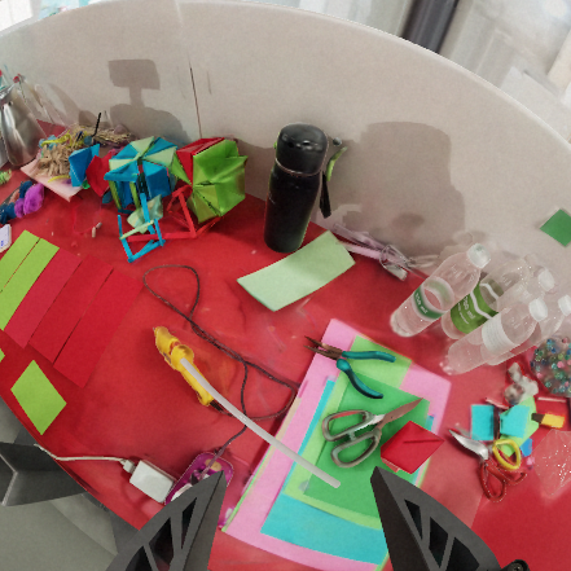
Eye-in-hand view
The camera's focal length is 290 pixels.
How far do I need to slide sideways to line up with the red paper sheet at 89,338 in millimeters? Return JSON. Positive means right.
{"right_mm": -321}
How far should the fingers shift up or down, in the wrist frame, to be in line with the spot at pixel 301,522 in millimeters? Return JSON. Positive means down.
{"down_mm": 315}
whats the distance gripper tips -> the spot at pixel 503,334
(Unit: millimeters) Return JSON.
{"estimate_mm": 412}
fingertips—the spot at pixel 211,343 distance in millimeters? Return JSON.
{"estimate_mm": 357}
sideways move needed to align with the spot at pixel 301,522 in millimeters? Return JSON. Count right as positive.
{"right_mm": 24}
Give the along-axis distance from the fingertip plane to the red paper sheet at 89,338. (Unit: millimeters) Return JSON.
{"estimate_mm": 292}
